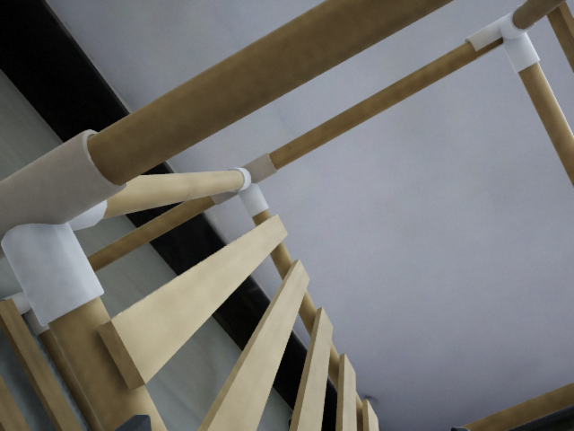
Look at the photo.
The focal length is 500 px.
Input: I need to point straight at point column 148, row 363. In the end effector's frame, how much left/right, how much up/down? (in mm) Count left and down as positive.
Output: 50, 21
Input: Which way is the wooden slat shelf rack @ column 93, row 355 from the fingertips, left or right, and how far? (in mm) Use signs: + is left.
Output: 65
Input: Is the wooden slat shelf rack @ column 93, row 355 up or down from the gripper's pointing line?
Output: down
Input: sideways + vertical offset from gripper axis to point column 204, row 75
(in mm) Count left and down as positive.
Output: 29, -69
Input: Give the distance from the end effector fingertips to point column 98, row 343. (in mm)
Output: 82
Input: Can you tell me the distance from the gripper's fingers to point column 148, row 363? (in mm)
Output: 76
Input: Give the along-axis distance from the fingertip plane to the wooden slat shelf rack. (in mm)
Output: 48
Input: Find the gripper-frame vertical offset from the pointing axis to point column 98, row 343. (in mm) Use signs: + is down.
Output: 11
